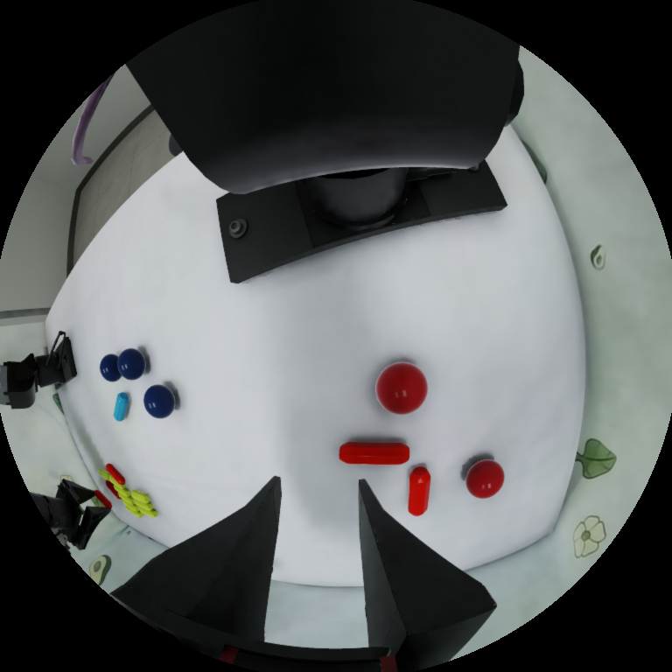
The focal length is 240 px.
What's the range from the camera to the red ball at pixel (402, 395)?
[1] 0.19 meters
[2] 0.28 meters
[3] 0.40 meters
[4] 0.13 meters
[4]
What's the range from the camera to the point at (208, 398)?
[1] 0.19 meters
[2] 0.36 meters
[1]
What's the range from the camera to the dark blue ball at pixel (161, 398)?
[1] 0.34 meters
[2] 0.09 meters
[3] 0.17 meters
[4] 0.68 meters
[3]
What's the range from the camera to the point at (136, 192)?
[1] 0.18 meters
[2] 0.10 meters
[1]
What's the range from the camera to the point at (548, 228)?
[1] 0.13 meters
[2] 0.25 meters
[1]
What's the range from the camera to the point at (346, 505)?
[1] 0.72 meters
[2] 0.18 meters
[3] 1.45 meters
[4] 0.36 meters
[2]
What's the z-distance of the point at (311, 593) from the camera?
[1] 0.19 meters
[2] 0.37 meters
[1]
need distance the red ball at pixel (402, 395) to the dark blue ball at pixel (161, 398)
[1] 0.20 meters
[2] 0.39 meters
[1]
